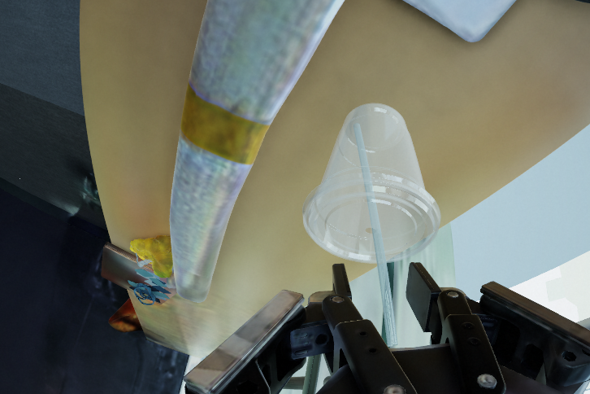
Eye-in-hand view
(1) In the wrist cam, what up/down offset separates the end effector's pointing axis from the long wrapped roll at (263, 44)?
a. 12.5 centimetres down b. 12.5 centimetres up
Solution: b. 12.5 centimetres up
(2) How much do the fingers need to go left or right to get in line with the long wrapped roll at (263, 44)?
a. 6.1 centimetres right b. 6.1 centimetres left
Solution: b. 6.1 centimetres left
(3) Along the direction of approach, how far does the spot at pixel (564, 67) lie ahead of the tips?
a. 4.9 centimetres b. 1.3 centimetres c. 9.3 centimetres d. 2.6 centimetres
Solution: a. 4.9 centimetres
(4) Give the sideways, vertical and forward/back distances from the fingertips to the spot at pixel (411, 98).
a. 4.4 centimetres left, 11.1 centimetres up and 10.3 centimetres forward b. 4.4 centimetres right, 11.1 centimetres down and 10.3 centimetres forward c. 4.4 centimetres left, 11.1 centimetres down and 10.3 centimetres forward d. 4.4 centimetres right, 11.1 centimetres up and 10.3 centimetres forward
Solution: d. 4.4 centimetres right, 11.1 centimetres up and 10.3 centimetres forward
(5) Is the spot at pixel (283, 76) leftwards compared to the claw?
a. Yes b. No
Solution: a. Yes
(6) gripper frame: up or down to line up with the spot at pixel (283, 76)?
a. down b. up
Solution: b. up
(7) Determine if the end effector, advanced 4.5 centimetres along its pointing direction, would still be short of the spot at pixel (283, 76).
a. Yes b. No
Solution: b. No
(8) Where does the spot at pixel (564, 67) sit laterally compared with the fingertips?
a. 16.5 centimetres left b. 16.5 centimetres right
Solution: b. 16.5 centimetres right
